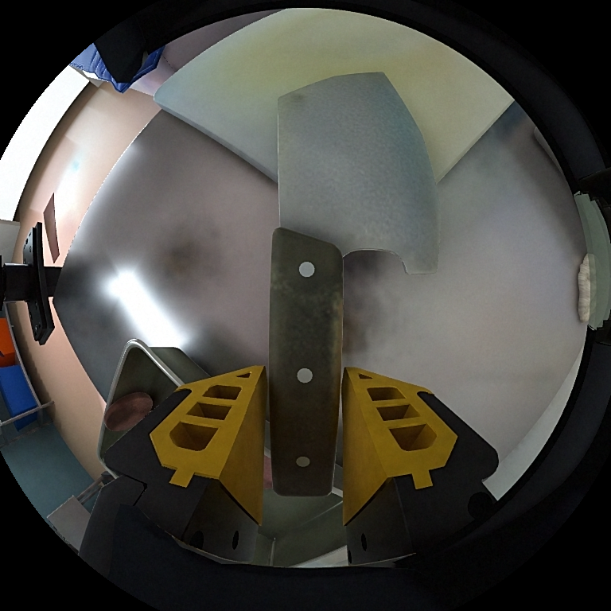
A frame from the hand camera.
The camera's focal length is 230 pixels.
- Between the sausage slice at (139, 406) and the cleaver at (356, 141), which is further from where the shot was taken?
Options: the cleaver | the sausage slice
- the sausage slice
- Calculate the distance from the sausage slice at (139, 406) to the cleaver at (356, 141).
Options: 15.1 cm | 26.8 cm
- 26.8 cm
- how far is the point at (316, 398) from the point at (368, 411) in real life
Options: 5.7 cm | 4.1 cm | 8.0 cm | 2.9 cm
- 2.9 cm
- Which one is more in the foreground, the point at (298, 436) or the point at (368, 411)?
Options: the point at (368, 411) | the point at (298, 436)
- the point at (368, 411)
